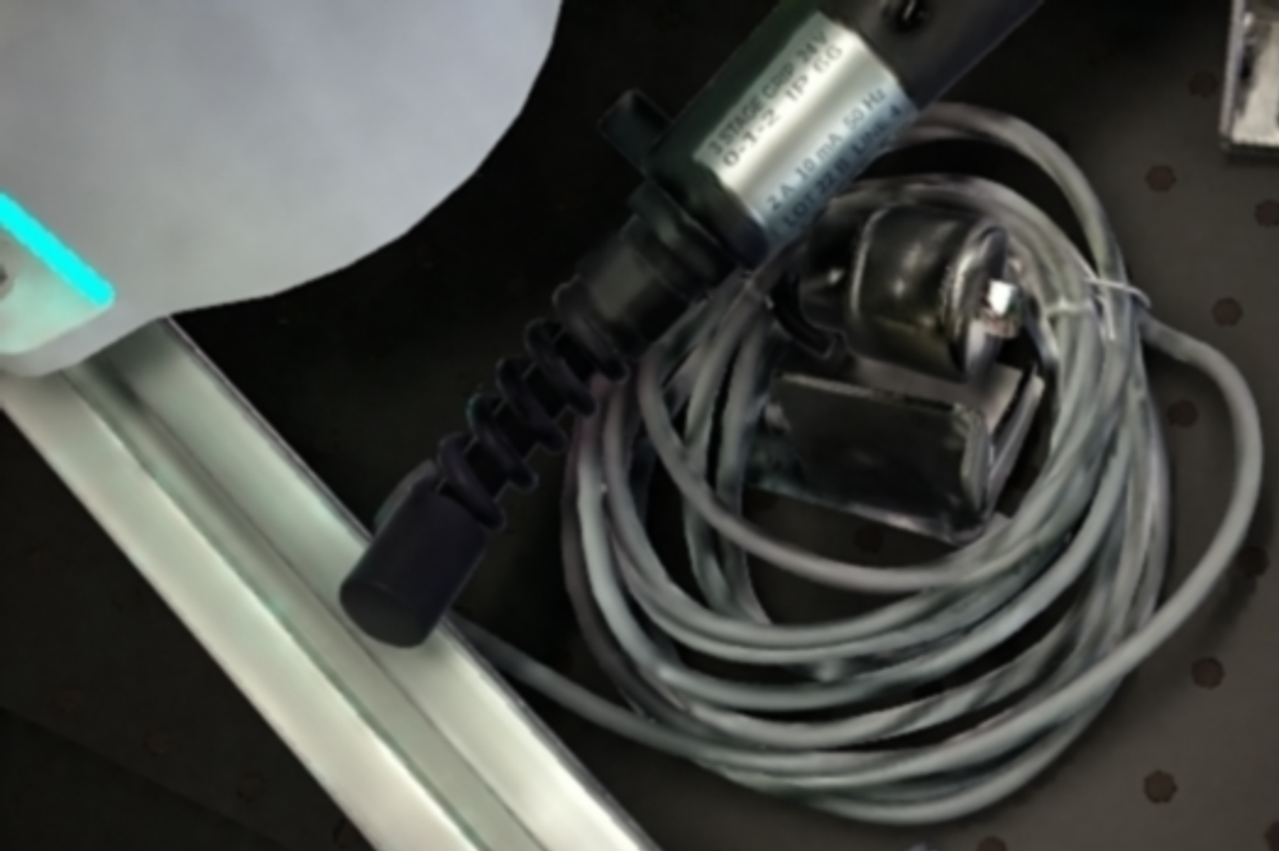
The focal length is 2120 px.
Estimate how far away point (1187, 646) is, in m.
0.432
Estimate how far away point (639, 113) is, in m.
0.448
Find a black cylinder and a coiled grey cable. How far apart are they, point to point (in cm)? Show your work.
Black cylinder: at (725, 184), depth ~ 42.6 cm
Coiled grey cable: at (1094, 387), depth ~ 42.7 cm
Difference in the image plane ~ 8.5 cm
Depth difference = 42.7 - 42.6 = 0.1 cm
Straight-line distance = sqrt(difference in the image plane**2 + depth difference**2) = sqrt(8.5**2 + 0.1**2) = 8.5 cm
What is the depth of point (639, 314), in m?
0.426
